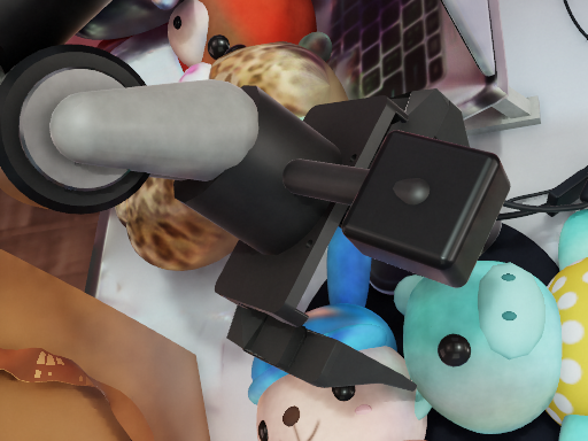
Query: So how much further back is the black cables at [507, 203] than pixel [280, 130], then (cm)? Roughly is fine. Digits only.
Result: 11
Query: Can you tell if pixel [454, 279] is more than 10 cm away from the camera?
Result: yep
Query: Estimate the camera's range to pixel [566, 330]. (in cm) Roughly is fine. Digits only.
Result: 36
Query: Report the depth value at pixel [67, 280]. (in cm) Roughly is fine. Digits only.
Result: 168
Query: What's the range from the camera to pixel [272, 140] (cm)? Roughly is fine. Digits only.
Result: 28
